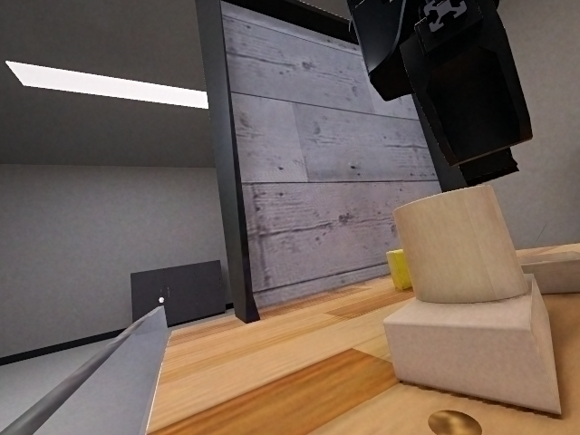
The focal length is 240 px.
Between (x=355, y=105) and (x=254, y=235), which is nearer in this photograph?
(x=254, y=235)

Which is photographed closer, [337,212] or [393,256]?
[393,256]

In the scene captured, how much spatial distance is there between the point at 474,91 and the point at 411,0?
43 millimetres

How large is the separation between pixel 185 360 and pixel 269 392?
63 millimetres

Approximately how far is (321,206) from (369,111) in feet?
0.605

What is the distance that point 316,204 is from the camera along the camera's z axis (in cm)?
27.0

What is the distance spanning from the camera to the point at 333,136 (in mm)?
308

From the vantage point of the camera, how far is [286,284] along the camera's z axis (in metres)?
0.232

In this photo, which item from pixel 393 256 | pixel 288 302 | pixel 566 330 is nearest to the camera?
pixel 566 330

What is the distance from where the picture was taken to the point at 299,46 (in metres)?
0.325

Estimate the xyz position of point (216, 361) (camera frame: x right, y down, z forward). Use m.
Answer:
(-0.031, 0.061, 0.101)

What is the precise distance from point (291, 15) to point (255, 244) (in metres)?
0.315

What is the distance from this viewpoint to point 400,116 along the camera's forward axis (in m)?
0.376

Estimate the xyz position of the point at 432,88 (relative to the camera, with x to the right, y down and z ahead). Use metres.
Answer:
(0.053, -0.048, 0.086)

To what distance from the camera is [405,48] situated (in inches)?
3.44

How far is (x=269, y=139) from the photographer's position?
0.875ft

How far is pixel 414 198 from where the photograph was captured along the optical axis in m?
0.340
